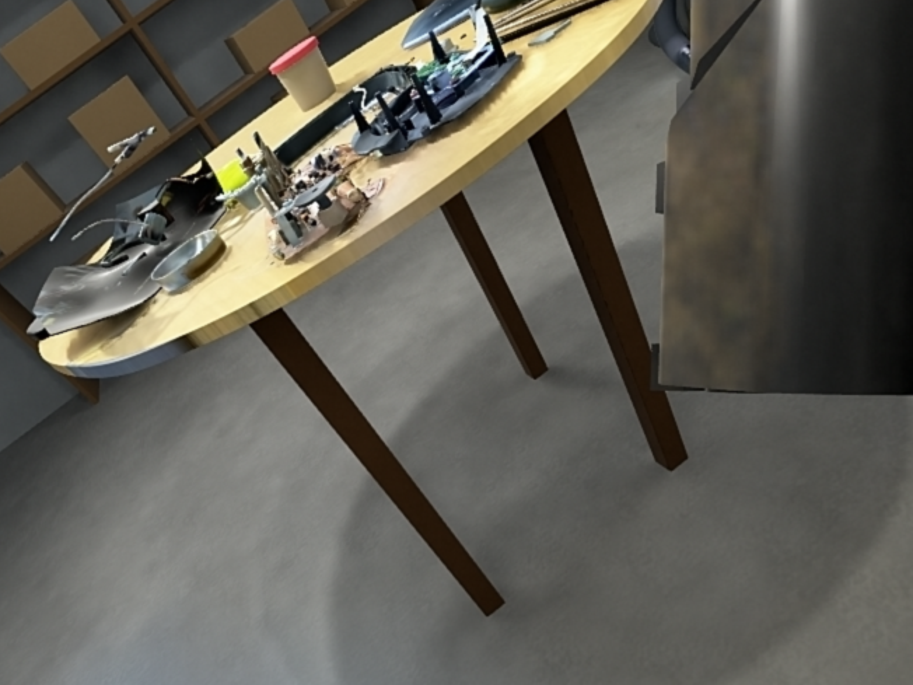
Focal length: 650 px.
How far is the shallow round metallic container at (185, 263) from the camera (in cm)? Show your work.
Real size ~ 8.8 cm
Edges: (159, 284), (221, 237)
Apparent size = sqrt((221 - 159)**2 + (284 - 237)**2) = 78 px
Distance from the camera = focal length * real size / apparent size = 650 * 8.8 / 78 = 73.3 cm
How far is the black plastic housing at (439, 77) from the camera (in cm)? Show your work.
Real size ~ 18.4 cm
Edges: (351, 144), (496, 34)
Apparent size = sqrt((496 - 351)**2 + (144 - 34)**2) = 182 px
Distance from the camera = focal length * real size / apparent size = 650 * 18.4 / 182 = 65.7 cm
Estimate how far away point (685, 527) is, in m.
1.123
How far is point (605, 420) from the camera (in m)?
1.388
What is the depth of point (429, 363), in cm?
189.2
